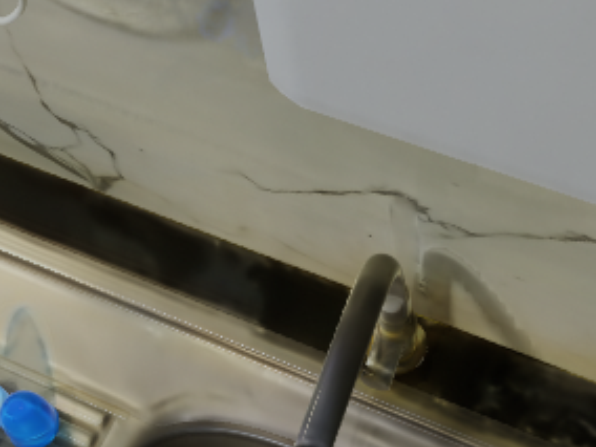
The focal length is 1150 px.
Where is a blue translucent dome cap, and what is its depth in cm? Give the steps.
Location: (24, 429)
Edges: (10, 437), (47, 400)
Span in pixels = √((47 - 10)² + (437 - 400)²) = 52 px
Real span ≈ 4.5 cm
Distance from the camera = focal length · real span / span in pixels = 1150 · 4.5 / 52 = 99.5 cm
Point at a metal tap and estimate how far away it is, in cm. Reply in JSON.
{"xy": [372, 317], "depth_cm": 84.0}
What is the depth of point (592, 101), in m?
0.420
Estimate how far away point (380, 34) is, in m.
0.443
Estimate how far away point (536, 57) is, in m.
0.413
